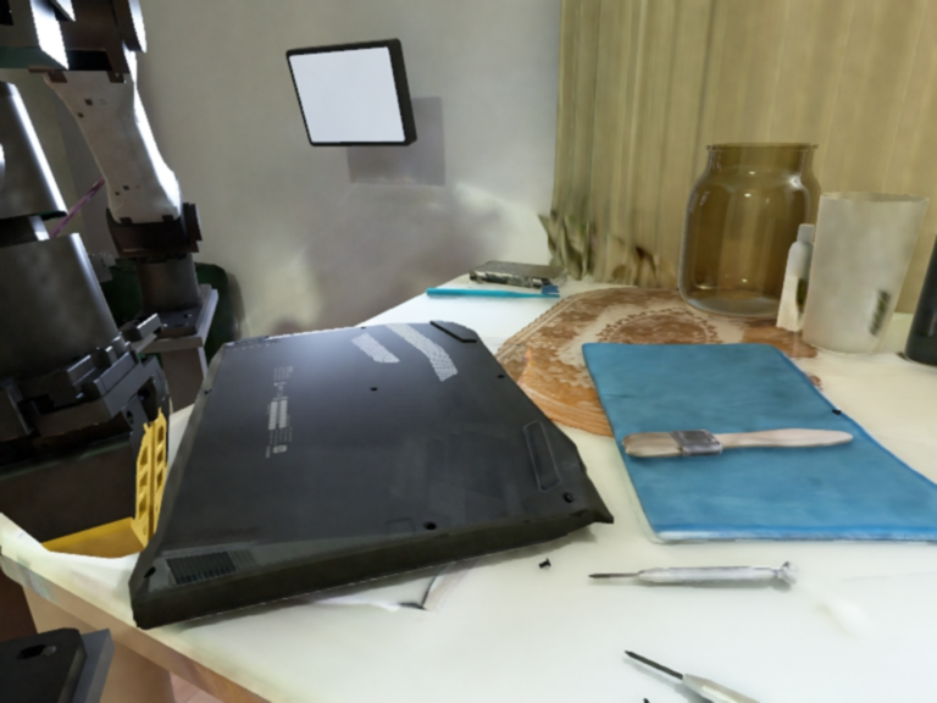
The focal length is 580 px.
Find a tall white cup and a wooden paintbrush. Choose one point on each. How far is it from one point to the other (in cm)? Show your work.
Tall white cup: pixel (850, 289), depth ~ 55.7 cm
Wooden paintbrush: pixel (802, 439), depth ~ 40.3 cm
Offset across the image ~ 18.1 cm
Depth offset = 55.7 - 40.3 = 15.4 cm
Distance = sqrt(offset across the image**2 + depth offset**2) = sqrt(18.1**2 + 15.4**2) = 23.8 cm
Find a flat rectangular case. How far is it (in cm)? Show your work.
Pixel: (526, 275)
Edges: (469, 270), (567, 280)
Size in the image = sqrt((567 - 469)**2 + (280 - 270)**2) = 99 px
Physical size ~ 14.5 cm
Distance = focal length * physical size / size in the image = 580 * 14.5 / 99 = 84.9 cm
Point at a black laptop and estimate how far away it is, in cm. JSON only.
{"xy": [316, 508], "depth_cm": 31.9}
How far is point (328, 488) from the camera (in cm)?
33.6
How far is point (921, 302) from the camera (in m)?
0.547
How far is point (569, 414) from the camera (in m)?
0.469
